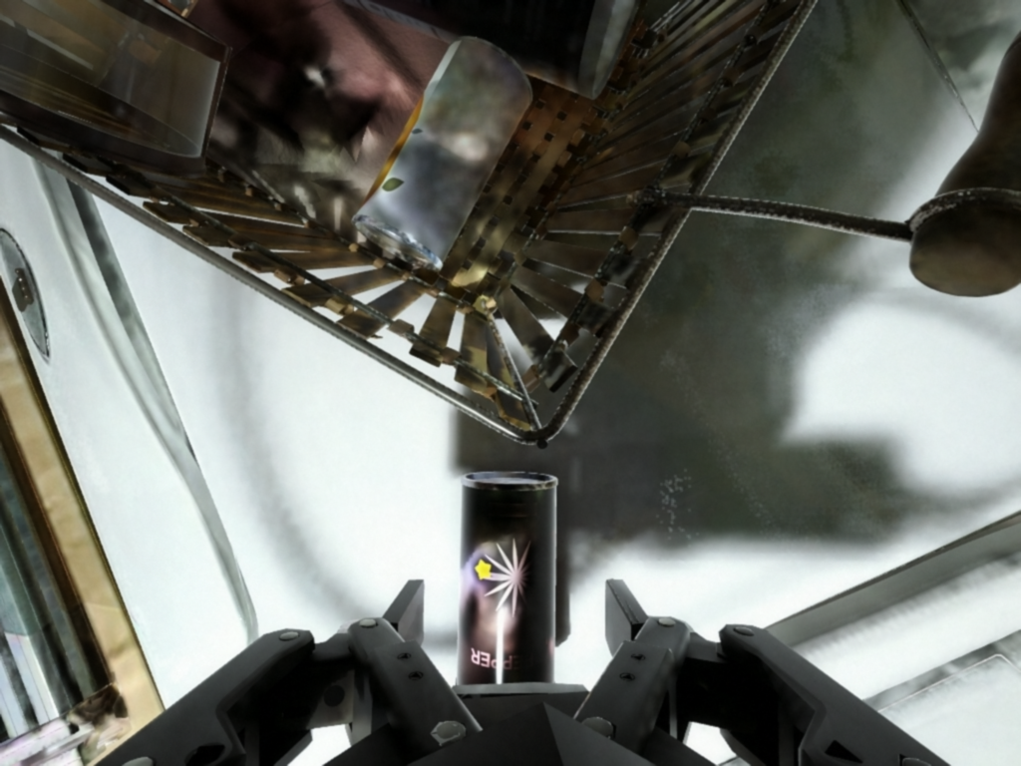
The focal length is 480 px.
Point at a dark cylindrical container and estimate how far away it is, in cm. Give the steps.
Location: (515, 531)
Edges: (458, 578), (555, 579)
Span in pixels = sqrt((555 - 458)^2 + (579 - 578)^2) = 97 px
True span ≈ 4.0 cm
Distance = focal length * true span / span in pixels = 480 * 4.0 / 97 = 19.8 cm
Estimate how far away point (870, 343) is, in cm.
23.4
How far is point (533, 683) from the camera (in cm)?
10.7
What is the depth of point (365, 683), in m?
0.11
